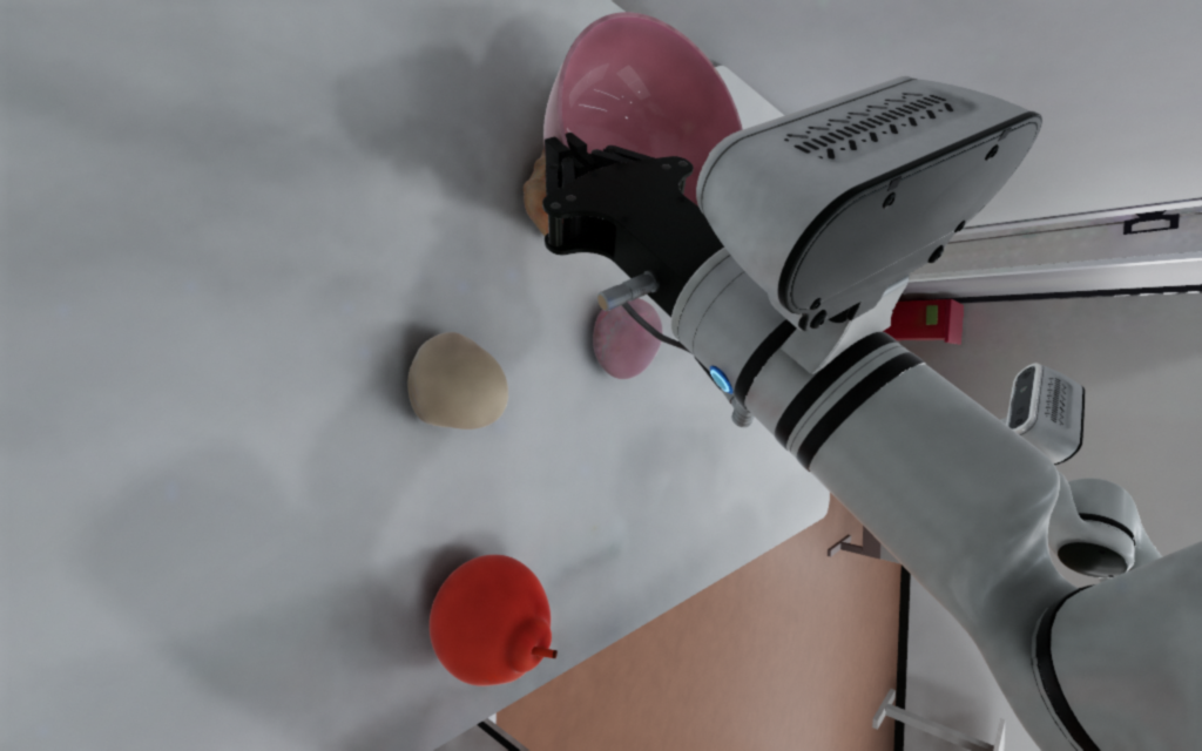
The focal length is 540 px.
From where the picture was taken, the red round fruit seen at <480, 636> is about 32 centimeters away.
The direct distance between the beige lumpy ball seen at <457, 364> and the red round fruit seen at <480, 636> works out to 16 centimeters.
Width-wise, the beige lumpy ball seen at <457, 364> comes in at 6 centimeters.
The real width of the red round fruit seen at <480, 636> is roughly 7 centimeters.
